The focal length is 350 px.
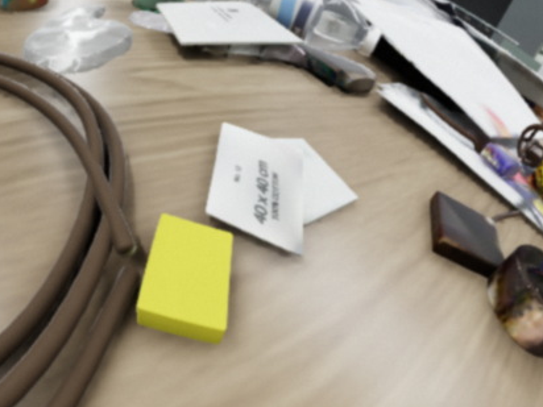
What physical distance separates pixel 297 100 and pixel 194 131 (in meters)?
0.083

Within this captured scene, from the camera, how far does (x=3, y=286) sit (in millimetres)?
77

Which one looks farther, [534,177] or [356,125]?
[534,177]

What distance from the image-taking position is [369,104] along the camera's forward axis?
0.252 m

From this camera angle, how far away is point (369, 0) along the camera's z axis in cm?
37.3

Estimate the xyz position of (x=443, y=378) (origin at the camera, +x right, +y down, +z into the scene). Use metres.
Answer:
(0.055, 0.060, 0.099)

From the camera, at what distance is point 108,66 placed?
17.1cm

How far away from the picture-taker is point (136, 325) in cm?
8.6

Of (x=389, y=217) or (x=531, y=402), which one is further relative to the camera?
(x=389, y=217)

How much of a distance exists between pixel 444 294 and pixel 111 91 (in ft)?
0.579

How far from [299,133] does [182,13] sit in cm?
13.3

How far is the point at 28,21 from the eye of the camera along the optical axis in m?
0.180

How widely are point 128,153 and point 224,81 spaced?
92 mm

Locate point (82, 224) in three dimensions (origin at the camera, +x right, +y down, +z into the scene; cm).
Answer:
(-5.5, 0.7, 9.2)

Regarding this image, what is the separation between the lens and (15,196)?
0.097 meters

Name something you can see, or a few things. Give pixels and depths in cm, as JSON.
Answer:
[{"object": "white tag", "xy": [264, 198], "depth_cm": 12.9}, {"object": "coiled brown cable", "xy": [112, 215], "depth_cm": 9.3}, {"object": "dark square block", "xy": [457, 235], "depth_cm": 14.7}]

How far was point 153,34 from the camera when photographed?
219 mm

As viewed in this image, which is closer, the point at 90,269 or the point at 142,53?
the point at 90,269
